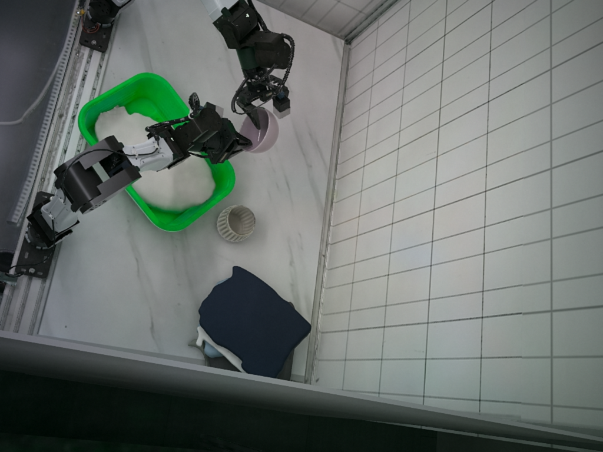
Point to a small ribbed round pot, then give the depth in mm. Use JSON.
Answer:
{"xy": [232, 217], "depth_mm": 1587}

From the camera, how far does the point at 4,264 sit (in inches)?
51.76

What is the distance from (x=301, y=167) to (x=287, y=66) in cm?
55.3

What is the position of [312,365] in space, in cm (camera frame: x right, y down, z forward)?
(3.3, 39.6, 164.2)

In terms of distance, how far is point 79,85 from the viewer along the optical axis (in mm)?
1467

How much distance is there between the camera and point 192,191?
1485 mm

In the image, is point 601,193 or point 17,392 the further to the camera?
point 17,392

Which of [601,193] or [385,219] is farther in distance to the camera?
[385,219]

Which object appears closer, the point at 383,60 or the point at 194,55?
the point at 194,55

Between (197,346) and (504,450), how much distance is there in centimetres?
154.6

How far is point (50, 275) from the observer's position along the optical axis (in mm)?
1341

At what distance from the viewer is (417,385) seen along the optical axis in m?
1.25

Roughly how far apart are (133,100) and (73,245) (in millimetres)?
415

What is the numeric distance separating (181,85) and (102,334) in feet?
2.30

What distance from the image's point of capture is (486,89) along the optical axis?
1.29m

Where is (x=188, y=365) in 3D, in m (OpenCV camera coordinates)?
(-0.101, 0.125, 0.515)

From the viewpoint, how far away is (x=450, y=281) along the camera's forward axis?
4.047 feet

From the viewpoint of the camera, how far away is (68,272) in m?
1.36
